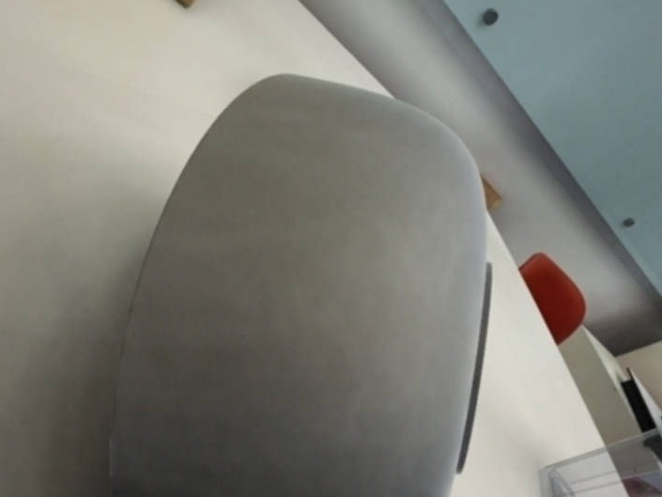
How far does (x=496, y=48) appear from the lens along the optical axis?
81.0 centimetres

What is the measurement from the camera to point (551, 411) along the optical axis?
52.6cm

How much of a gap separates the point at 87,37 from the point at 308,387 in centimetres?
27.0

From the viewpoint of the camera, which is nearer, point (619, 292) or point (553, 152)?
point (553, 152)

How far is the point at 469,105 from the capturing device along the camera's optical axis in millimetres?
928

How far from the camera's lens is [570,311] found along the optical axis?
1.082 meters

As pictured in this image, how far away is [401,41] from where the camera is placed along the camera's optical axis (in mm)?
809

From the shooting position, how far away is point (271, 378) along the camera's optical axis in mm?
76

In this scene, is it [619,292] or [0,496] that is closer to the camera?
[0,496]

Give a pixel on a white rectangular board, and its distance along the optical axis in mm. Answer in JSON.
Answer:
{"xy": [648, 407], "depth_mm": 1303}

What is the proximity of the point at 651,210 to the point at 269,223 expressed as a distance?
1393mm

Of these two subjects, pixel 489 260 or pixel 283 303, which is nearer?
pixel 283 303

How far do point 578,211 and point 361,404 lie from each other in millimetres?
1313

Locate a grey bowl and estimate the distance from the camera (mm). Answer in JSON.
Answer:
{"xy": [316, 462], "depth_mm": 77}

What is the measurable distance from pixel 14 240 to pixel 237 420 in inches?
5.30

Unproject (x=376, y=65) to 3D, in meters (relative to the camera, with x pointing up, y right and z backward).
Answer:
(0.348, 0.082, -0.837)

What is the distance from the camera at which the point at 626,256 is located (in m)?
1.371

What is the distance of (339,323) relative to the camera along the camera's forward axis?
7.8cm

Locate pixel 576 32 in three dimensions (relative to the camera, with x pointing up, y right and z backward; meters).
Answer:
(0.383, 0.430, -0.807)
